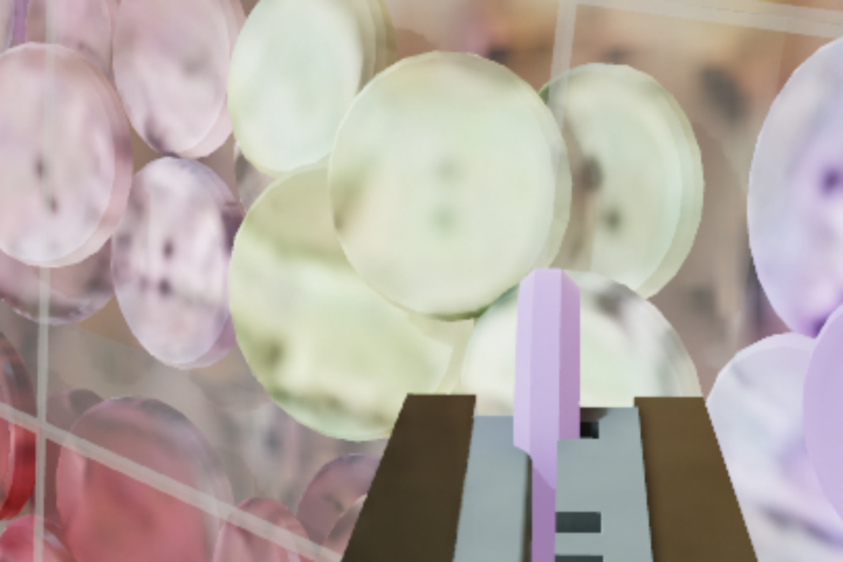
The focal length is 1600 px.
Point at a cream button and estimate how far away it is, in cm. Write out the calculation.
Position in the image: (443, 122)
Edges: (417, 317), (447, 52)
Size in pixels = √((447 - 417)² + (317 - 52)²) = 267 px
True size ≈ 2.4 cm
Distance from the camera = focal length · true size / size in pixels = 1600 · 2.4 / 267 = 14.4 cm
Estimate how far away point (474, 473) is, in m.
0.074
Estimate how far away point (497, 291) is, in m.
0.144
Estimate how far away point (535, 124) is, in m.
0.139
